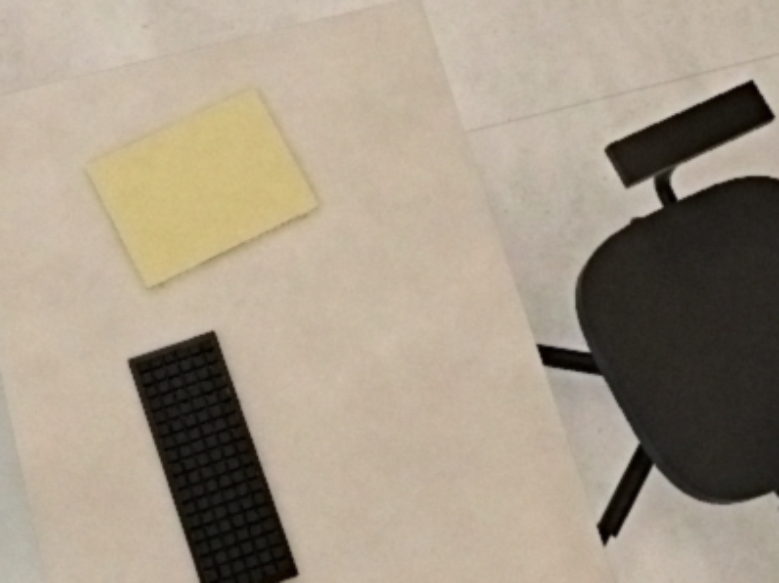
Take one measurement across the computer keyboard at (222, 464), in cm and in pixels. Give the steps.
Physical size ≈ 12.9 cm
Endpoints: (168, 483), (257, 453)
Apparent size = sqrt((257 - 168)^2 + (483 - 453)^2) = 94 px
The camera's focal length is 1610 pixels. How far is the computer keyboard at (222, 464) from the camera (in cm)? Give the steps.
Distance from the camera = focal length * physical size / apparent size = 1610 * 12.9 / 94 = 220.9 cm
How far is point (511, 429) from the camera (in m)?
2.270
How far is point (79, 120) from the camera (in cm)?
239.8
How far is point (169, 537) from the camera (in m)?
2.200
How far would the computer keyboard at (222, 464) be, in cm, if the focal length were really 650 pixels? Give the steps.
Distance from the camera = focal length * physical size / apparent size = 650 * 12.9 / 94 = 89.2 cm
